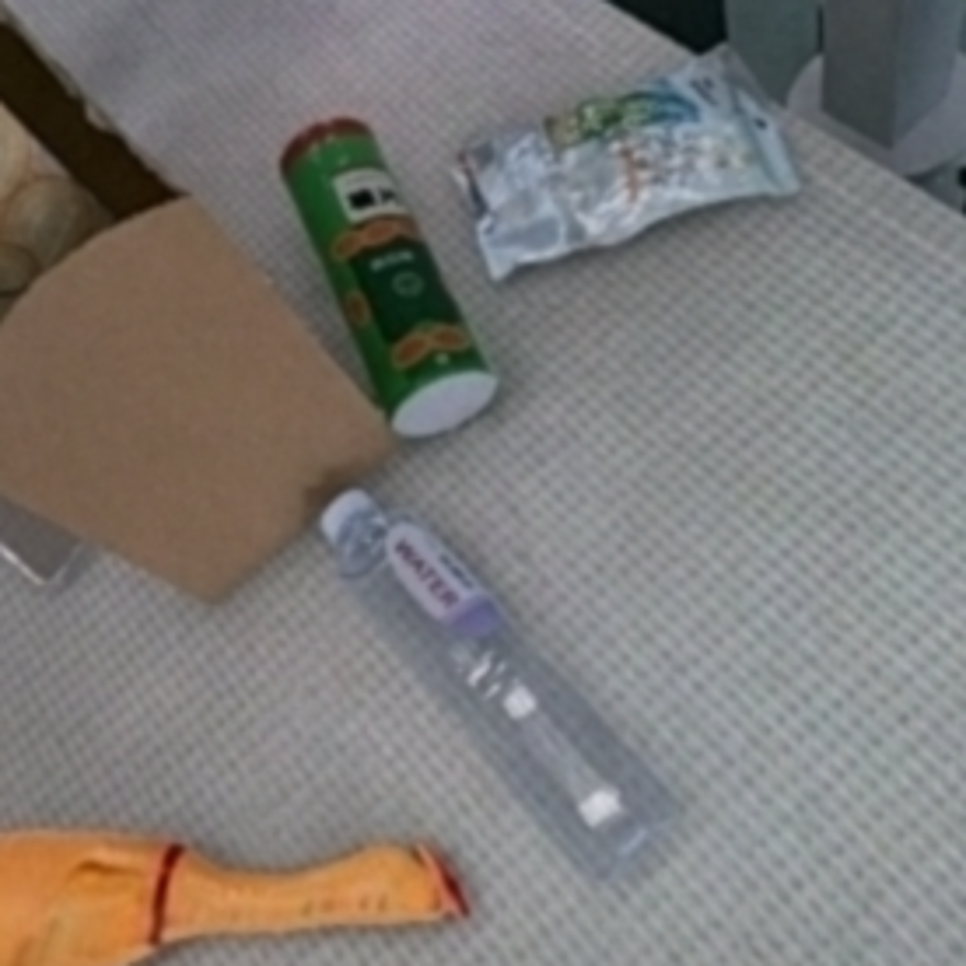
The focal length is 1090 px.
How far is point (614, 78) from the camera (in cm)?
71.3
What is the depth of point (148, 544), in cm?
56.9
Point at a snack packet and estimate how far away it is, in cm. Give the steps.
Position in the image: (628, 152)
Opposite edges: (480, 223), (776, 112)
Apparent size = sqrt((776 - 480)^2 + (223 - 112)^2) = 316 px
Real size ≈ 18.8 cm
Distance = focal length * real size / apparent size = 1090 * 18.8 / 316 = 64.8 cm
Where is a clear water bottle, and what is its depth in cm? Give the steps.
Position in the image: (565, 778)
Opposite edges: (347, 524), (646, 853)
Apparent size = sqrt((646 - 347)^2 + (853 - 524)^2) = 445 px
Real size ≈ 21.1 cm
Distance = focal length * real size / apparent size = 1090 * 21.1 / 445 = 51.7 cm
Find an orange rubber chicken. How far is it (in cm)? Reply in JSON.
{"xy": [22, 943], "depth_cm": 53.9}
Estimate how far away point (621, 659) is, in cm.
56.2
